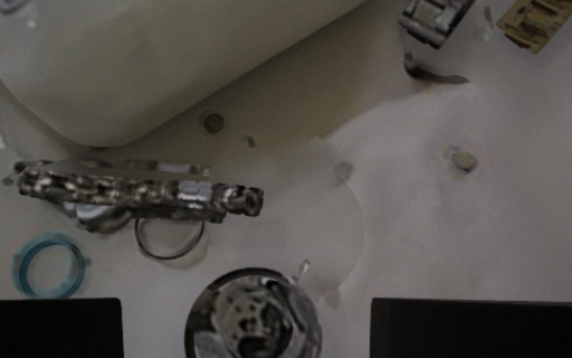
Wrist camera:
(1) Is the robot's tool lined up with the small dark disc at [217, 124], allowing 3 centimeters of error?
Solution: No
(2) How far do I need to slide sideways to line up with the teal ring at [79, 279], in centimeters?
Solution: 5.0 centimeters left, more or less.
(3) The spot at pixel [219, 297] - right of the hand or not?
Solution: No
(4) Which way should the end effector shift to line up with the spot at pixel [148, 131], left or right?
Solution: Left.
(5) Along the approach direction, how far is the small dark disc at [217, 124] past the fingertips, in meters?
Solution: It's 0.062 meters.
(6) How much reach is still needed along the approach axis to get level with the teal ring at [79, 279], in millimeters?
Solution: I'd say 42 millimeters.
